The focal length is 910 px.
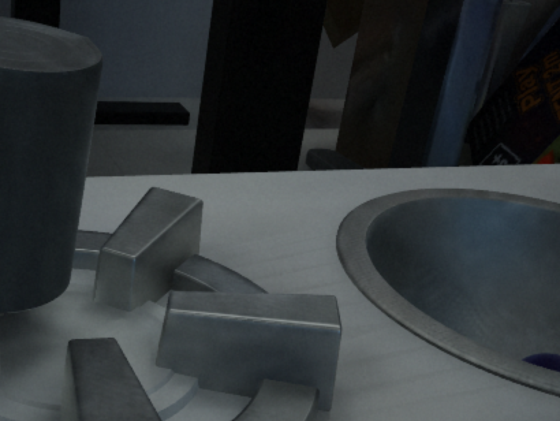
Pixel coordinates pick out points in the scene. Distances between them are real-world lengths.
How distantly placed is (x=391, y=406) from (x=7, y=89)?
13.1 centimetres

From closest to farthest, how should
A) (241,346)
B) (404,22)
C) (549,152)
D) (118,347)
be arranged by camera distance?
1. (118,347)
2. (241,346)
3. (549,152)
4. (404,22)

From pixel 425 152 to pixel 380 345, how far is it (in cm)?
112.9

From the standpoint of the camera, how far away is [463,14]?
1.301 m

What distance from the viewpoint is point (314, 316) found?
234mm

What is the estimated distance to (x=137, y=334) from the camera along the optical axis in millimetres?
249

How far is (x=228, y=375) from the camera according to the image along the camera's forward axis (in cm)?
23.6

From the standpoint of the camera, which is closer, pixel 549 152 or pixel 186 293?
pixel 186 293

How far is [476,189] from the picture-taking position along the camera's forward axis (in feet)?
1.372

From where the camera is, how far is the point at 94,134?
1699mm

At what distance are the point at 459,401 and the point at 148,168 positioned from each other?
136.4 cm

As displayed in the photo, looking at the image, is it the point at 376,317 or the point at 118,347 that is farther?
the point at 376,317

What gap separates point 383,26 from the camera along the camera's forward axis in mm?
1648

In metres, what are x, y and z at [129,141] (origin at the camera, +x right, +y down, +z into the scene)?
(-0.283, -0.129, 1.695)

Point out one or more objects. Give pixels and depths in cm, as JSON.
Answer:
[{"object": "grey sink bowl", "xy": [465, 304], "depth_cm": 40.2}, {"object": "gray cylinder", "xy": [3, 178], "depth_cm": 20.0}]

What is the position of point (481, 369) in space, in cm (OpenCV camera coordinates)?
(6.0, 4.7, 27.3)

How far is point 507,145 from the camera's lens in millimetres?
1390

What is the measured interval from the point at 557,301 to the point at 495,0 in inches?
38.81
